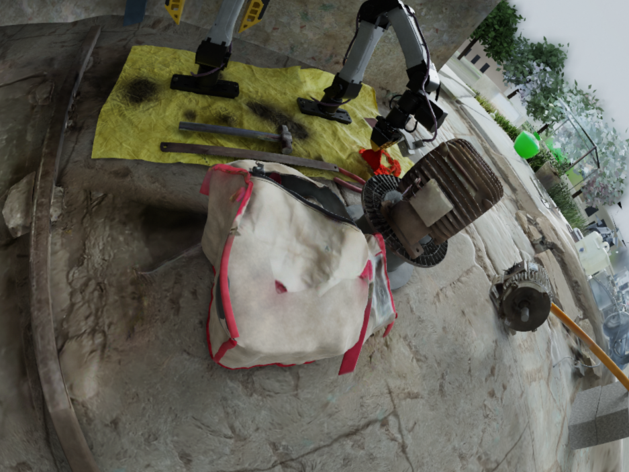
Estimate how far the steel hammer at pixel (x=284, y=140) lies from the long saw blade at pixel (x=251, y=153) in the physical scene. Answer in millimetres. 103 millimeters.
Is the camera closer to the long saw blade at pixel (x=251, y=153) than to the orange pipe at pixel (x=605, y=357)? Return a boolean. True
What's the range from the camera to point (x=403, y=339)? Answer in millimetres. 583 millimeters.
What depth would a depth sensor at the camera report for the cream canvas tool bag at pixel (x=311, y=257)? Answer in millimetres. 319 millimeters.
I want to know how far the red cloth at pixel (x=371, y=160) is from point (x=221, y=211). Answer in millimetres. 569 millimeters.
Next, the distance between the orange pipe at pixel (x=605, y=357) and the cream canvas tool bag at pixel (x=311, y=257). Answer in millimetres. 1759 millimeters.
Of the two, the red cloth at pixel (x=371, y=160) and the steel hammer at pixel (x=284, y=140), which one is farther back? The red cloth.
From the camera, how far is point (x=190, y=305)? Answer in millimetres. 405 millimeters.
